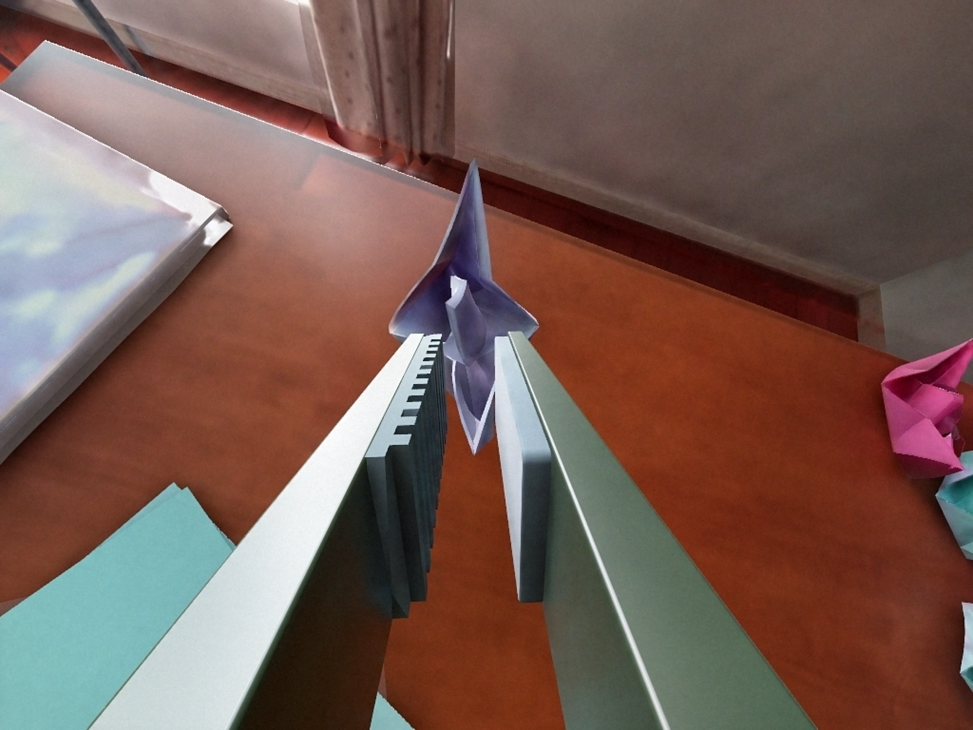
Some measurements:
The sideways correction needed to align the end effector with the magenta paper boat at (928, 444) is 24.0 centimeters right.
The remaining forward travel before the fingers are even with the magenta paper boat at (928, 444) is 6.8 centimeters.
